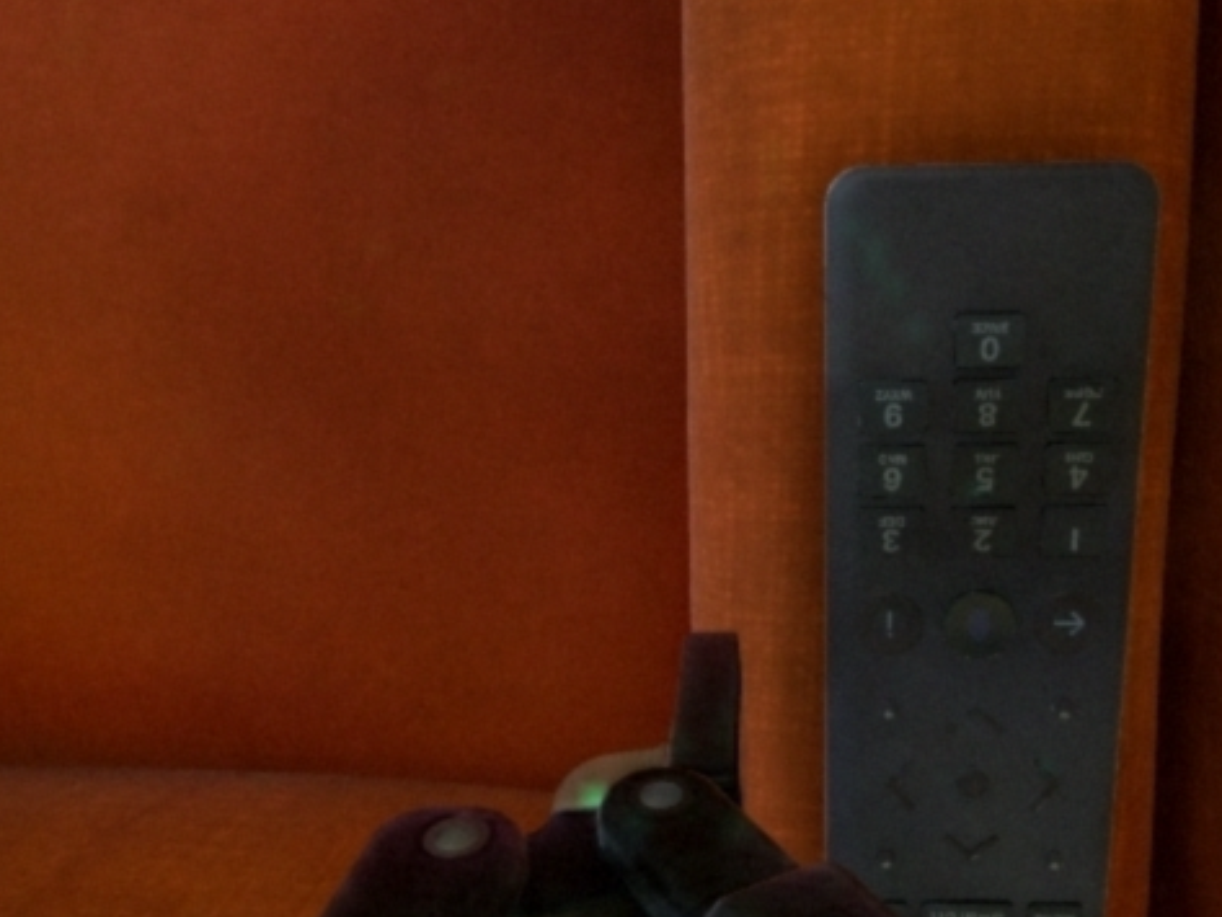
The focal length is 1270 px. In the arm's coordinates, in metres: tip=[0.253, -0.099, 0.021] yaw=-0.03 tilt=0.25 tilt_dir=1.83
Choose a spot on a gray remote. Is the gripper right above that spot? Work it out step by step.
Gray remote: at (959, 461)
Going straight down, the gripper lands at: (968, 644)
Gap right in the picture ≈ -0.001 m
Gap up in the picture ≈ 0.028 m
Picture right, in the arm's axes = (cos(yaw), sin(yaw)) = (cos(-0.03), sin(-0.03)) = (1.000, -0.030)
Picture up, in the arm's axes = (-sin(yaw), cos(yaw)) = (0.030, 1.000)
Move = gap right × picture right + gap up × picture up = -0.001 × (1.000, -0.030) + 0.028 × (0.030, 1.000) = (0.000, 0.028) m
Goal = tip + move = (0.253, -0.099) + (0.000, 0.028) = (0.253, -0.071) m
Distance to move = √(0.000² + 0.028²) = 0.028 m
Lined up (within 0.02 m)? 0.028 ≥ 0.02, so no
